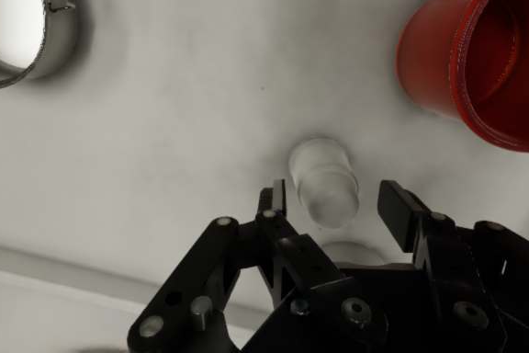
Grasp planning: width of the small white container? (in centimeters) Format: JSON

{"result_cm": 3.5}

